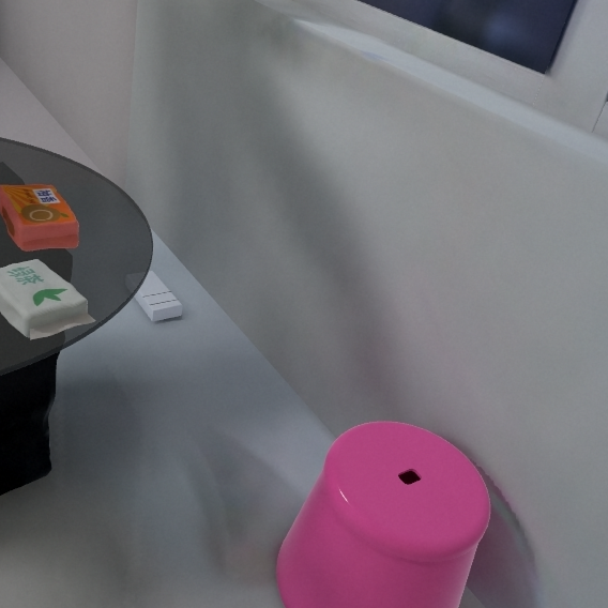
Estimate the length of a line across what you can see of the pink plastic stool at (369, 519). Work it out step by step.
True span ≈ 25.2 cm
Edge pixels: (295, 519), (489, 519)
Span in the image = 489 - 295 = 194 px
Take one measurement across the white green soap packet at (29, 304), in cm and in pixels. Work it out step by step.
True span ≈ 6.8 cm
Edge pixels: (10, 324), (58, 276)
Span in the image = sqrt((58 - 10)^2 + (324 - 276)^2) = 68 px
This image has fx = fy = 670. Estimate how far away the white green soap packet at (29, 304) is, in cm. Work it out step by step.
Depth = focal length * true span / span in the image = 670 * 6.8 / 68 = 67.0 cm
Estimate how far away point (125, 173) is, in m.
1.798
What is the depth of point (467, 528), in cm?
78.9
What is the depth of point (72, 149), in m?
2.048
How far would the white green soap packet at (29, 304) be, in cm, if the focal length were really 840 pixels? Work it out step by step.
Depth = focal length * true span / span in the image = 840 * 6.8 / 68 = 84.0 cm
